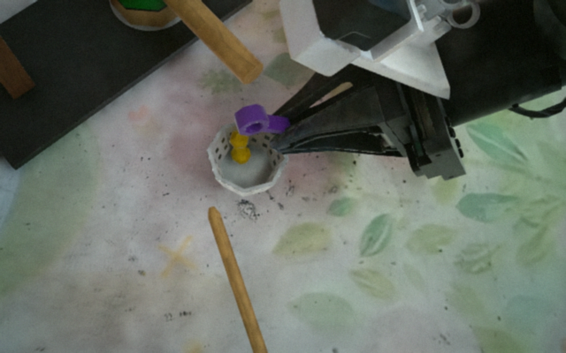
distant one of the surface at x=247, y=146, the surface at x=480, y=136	the surface at x=480, y=136
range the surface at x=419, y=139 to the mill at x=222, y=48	152 mm
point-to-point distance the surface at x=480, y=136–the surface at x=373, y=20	251 mm
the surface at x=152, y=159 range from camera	422 mm
